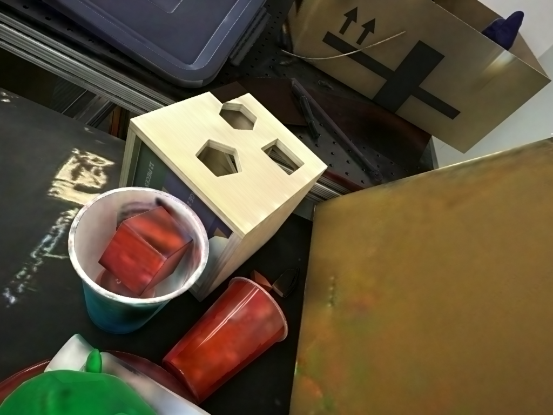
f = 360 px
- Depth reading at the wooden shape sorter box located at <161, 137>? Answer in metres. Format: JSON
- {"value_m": 0.309}
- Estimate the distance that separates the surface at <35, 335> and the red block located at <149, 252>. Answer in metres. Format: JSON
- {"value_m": 0.142}
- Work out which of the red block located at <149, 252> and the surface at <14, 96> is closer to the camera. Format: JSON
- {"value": "red block located at <149, 252>"}
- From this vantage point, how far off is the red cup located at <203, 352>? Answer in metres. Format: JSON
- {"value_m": 0.298}
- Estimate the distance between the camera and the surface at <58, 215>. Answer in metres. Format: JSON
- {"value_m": 0.377}
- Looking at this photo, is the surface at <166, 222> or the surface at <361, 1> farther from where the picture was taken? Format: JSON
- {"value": "surface at <361, 1>"}
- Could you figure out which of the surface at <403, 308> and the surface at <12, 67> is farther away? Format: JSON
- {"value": "surface at <12, 67>"}
